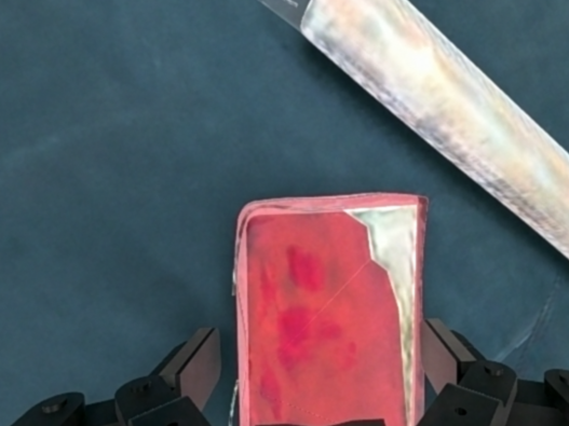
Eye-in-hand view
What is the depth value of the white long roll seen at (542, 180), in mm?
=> Approximately 126 mm.
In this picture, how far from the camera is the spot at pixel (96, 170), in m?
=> Approximately 0.147 m.
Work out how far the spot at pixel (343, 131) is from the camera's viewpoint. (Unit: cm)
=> Approximately 15.3 cm.
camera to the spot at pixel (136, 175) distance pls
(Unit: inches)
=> Approximately 5.8 in.
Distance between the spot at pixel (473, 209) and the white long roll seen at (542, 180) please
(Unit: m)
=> Approximately 0.039 m.
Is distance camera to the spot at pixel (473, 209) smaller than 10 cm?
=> No.
